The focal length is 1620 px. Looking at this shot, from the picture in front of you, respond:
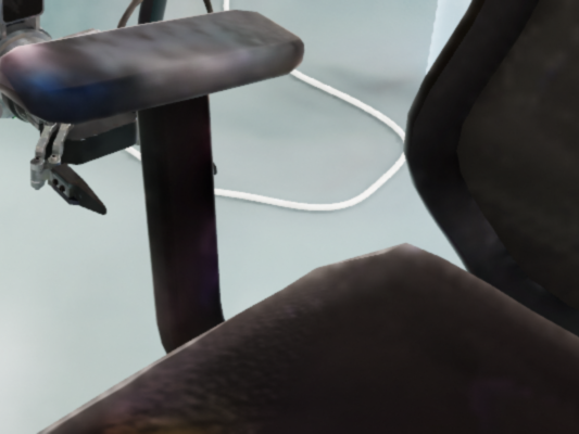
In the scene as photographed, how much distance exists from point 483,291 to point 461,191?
0.374ft

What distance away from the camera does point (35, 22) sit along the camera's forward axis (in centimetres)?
137.6

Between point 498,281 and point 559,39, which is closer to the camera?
point 559,39

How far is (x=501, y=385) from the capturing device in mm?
1177

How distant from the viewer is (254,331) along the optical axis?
1225 mm

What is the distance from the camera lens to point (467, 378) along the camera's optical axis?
1.181 metres

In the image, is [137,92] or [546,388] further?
[546,388]

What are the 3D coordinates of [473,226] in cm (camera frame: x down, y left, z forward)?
(0.8, -15.8, 140.1)

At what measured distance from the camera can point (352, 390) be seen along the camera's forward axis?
1.158m

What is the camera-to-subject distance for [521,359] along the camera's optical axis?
1.210 meters

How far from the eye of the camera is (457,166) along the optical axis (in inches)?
54.00

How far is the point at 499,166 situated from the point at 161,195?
306mm

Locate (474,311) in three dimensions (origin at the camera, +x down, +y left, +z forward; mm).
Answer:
(74, -144, 1263)

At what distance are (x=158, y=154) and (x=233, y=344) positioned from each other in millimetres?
154

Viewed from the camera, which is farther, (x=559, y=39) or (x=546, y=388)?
(x=559, y=39)

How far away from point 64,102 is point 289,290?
312 mm

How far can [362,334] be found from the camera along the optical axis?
121.8cm
